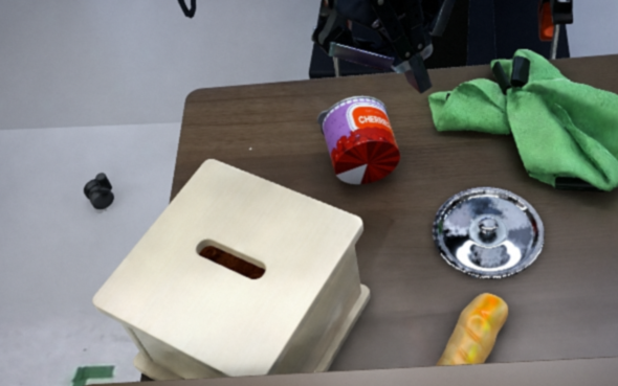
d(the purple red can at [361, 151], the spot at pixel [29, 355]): 42 in
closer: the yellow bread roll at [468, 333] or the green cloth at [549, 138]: the yellow bread roll
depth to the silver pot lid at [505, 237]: 26 in
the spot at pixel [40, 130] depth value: 74 in
